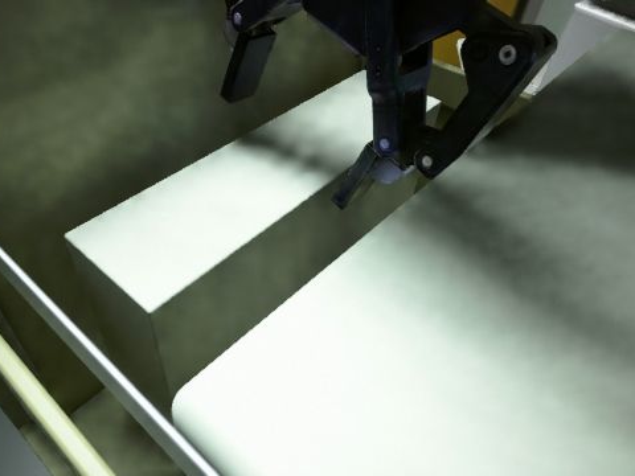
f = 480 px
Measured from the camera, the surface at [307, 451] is 0.09 m away.
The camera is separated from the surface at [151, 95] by 0.24 m.
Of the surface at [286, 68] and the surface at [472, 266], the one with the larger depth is the surface at [286, 68].
